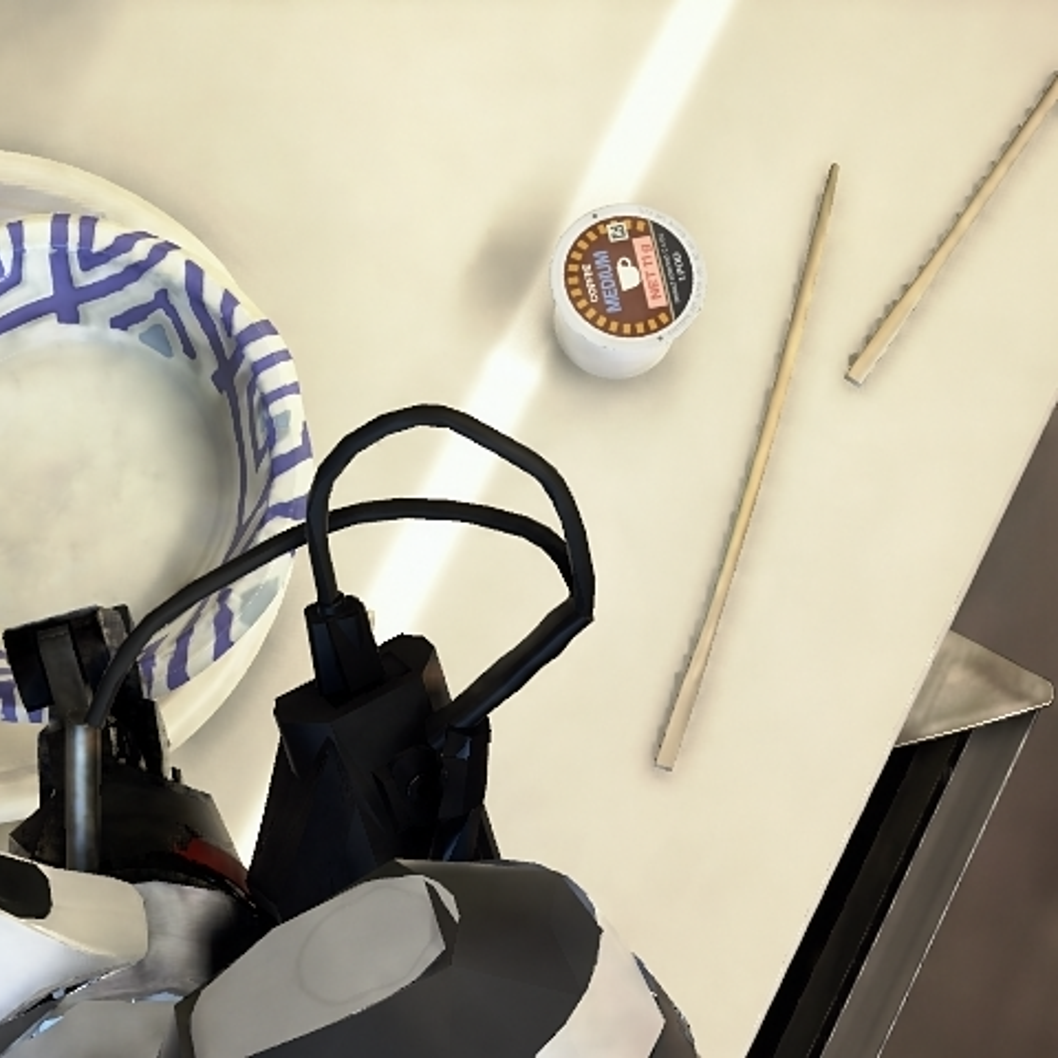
### width of the coffee pod at pixel (633, 270)?
6 cm

### Can you measure the chopstick at pixel (754, 483) to the coffee pod at pixel (633, 270)?
8 cm

### From the camera, how far is the chopstick at pixel (754, 483)?
136 cm

